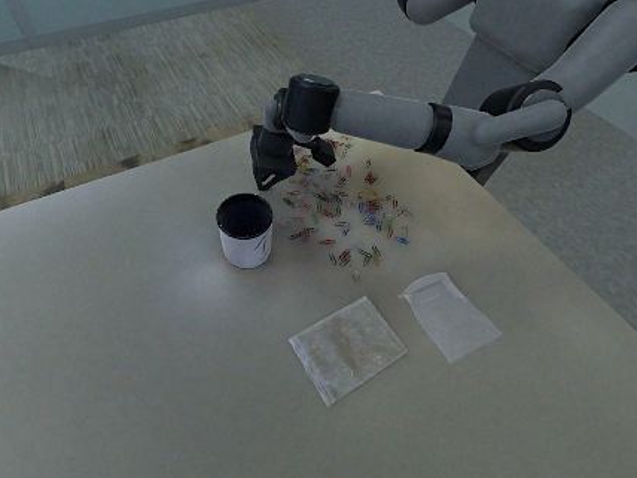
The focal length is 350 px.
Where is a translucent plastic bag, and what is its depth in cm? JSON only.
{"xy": [453, 314], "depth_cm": 51.8}
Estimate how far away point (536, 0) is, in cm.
57.4
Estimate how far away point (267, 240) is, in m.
0.54
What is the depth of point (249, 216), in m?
0.59
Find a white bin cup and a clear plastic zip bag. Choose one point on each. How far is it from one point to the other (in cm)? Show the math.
White bin cup: at (240, 250), depth ≈ 52.9 cm
Clear plastic zip bag: at (353, 341), depth ≈ 51.5 cm
Difference in the image plane ≈ 21.5 cm
Depth difference = 52.9 - 51.5 = 1.4 cm
Total distance = √(difference in the image plane² + depth difference²) = √(21.5² + 1.4²) = 21.5 cm
